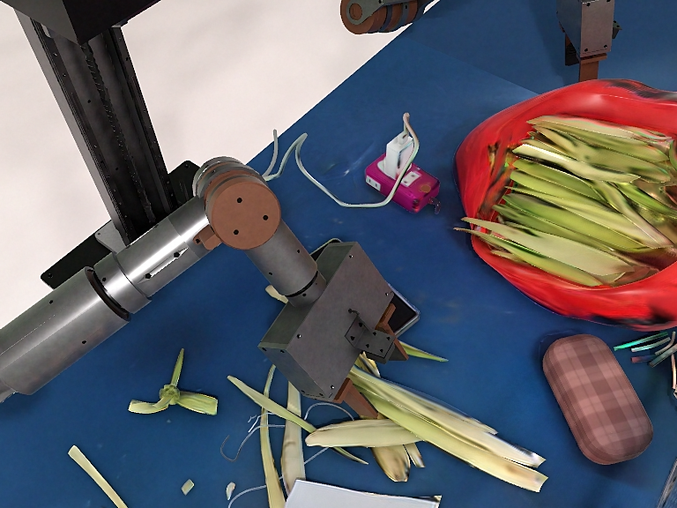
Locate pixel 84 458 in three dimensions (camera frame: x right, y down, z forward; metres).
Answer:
(-0.286, 0.230, 0.722)

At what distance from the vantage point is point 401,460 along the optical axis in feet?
2.34

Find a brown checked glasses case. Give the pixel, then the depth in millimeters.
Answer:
[584,389], 710 millimeters

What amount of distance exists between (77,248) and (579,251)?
114.5 cm

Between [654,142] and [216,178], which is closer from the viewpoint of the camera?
[216,178]

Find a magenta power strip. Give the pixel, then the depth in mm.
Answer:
[414, 189], 920 mm

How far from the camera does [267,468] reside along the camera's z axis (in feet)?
2.33

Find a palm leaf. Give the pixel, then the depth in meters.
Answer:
(393,459), 0.714 meters

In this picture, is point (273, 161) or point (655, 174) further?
point (273, 161)

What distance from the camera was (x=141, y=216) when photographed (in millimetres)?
1437

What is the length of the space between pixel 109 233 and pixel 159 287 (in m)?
1.05

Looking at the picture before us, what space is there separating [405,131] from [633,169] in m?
0.31

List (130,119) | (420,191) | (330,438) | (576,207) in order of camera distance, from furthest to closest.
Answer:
1. (130,119)
2. (420,191)
3. (576,207)
4. (330,438)

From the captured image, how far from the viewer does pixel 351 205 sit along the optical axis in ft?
2.83

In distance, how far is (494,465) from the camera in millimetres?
702

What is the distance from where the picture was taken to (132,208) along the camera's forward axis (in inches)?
55.14

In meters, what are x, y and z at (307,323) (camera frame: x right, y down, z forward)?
(-0.030, 0.067, 0.617)

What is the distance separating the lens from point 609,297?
75.4cm

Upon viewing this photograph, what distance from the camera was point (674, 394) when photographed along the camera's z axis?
735 mm

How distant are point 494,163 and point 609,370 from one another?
314 mm
